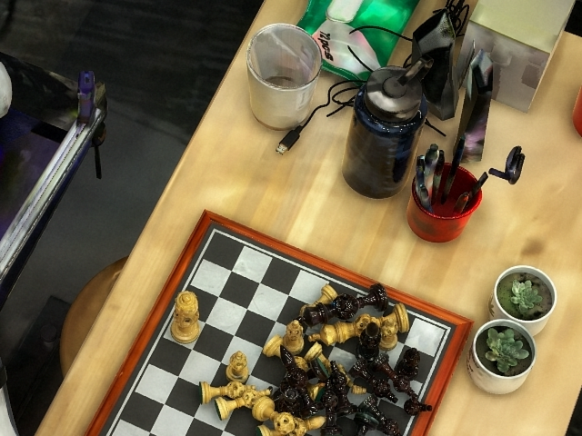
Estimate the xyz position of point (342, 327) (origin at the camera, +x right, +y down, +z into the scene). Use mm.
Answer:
(64, 135, 1787)

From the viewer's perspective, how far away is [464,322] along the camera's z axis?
183.2 centimetres

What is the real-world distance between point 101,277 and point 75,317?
0.076m

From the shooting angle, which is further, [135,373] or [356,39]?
[356,39]

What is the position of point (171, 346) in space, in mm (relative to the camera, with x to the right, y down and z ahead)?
(-148, 159, 1792)

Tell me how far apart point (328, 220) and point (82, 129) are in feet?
1.324

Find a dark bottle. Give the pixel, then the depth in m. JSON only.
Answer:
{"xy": [376, 153], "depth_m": 1.818}

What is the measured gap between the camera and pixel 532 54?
1.885m

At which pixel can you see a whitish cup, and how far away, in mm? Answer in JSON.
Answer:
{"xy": [290, 55], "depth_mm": 1937}

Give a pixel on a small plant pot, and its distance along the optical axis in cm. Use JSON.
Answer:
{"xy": [499, 358], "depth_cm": 176.5}

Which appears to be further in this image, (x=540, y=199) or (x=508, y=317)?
(x=540, y=199)

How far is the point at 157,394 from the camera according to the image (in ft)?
5.779

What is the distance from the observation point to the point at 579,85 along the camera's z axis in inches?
79.94

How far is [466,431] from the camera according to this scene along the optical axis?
1784 millimetres

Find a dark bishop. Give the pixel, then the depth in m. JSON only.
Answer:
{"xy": [294, 376], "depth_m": 1.728}

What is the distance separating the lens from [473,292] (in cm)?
187.2

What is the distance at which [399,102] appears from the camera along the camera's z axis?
5.752 feet

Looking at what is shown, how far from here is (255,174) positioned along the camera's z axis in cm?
193.4

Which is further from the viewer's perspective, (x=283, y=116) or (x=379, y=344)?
(x=283, y=116)

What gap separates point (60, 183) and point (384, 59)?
19.14 inches

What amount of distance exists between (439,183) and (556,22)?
0.261 meters
